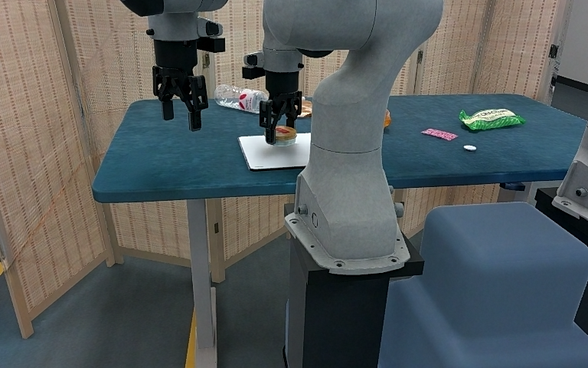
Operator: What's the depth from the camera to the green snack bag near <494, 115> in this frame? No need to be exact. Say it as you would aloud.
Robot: One hundred thirty-two centimetres
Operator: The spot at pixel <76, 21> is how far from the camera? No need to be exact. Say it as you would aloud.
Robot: One hundred fifty-eight centimetres
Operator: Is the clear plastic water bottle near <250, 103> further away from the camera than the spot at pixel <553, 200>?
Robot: Yes
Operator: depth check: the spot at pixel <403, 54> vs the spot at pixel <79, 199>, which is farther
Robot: The spot at pixel <79, 199>
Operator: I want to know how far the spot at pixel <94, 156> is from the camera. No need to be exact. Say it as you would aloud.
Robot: One hundred seventy-seven centimetres
